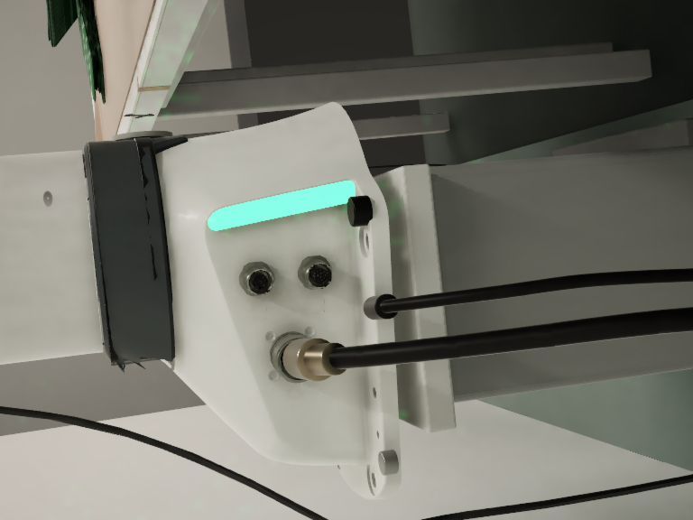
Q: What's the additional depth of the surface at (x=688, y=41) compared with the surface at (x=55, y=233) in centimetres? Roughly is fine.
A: 85 centimetres
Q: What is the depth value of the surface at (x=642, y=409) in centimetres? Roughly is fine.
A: 157 centimetres
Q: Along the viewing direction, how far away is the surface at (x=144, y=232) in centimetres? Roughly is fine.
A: 50 centimetres
